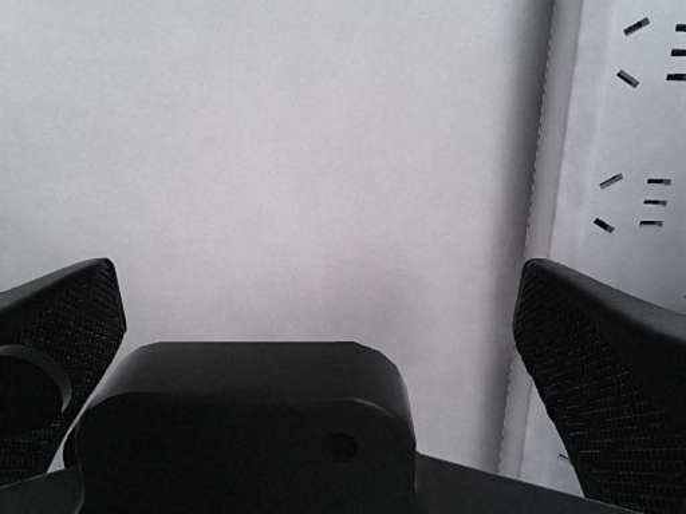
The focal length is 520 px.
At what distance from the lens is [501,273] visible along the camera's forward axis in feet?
0.64

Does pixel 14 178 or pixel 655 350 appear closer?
pixel 655 350

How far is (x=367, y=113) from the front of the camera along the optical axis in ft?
0.58

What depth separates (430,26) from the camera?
169mm

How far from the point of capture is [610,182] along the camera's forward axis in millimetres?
157

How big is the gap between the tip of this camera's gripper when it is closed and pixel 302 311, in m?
0.07

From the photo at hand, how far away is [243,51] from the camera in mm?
171

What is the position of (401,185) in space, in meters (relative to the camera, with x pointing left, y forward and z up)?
(-0.020, 0.184, 0.025)

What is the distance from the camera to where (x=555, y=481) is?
18.6 centimetres

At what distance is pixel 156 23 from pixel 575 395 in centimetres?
16.1

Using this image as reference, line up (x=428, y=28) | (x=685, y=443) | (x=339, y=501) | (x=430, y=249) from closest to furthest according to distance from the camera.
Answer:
(x=339, y=501)
(x=685, y=443)
(x=428, y=28)
(x=430, y=249)

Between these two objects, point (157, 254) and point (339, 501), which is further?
point (157, 254)

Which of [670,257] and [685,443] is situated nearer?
[685,443]

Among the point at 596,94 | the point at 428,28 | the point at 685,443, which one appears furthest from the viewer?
the point at 428,28

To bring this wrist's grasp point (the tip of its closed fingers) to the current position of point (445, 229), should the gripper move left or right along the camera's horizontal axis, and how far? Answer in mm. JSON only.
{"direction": "right", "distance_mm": 43}

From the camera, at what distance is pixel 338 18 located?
0.551 feet

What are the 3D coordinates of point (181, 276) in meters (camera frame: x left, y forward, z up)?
(0.060, 0.193, -0.007)

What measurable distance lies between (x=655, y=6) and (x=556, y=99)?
33mm

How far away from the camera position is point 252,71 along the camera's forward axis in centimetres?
17.3

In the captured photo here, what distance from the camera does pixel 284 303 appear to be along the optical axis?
0.20m

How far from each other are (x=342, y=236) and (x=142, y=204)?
2.82 inches

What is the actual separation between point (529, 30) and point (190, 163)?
4.76 inches

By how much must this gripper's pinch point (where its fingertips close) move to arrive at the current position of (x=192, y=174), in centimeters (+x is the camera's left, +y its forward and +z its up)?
(4.7, 5.1, 3.7)

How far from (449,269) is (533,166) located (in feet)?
0.15

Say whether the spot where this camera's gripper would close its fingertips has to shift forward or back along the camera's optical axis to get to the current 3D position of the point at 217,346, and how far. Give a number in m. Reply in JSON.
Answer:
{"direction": "back", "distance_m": 0.095}

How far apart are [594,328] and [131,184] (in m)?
0.15

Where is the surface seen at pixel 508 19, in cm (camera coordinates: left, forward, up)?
(-5.3, 16.8, 7.6)
